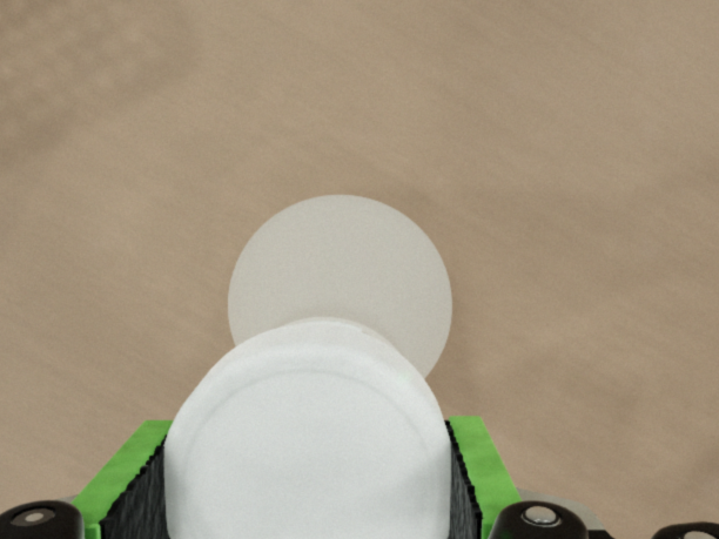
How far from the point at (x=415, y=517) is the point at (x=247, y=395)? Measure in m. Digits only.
0.038
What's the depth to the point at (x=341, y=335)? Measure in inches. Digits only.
5.0
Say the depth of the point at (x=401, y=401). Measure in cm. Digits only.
12.0
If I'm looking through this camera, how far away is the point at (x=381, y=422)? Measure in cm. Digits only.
12.1
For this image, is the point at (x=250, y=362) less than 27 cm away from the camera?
yes
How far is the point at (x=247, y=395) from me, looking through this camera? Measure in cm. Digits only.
12.0
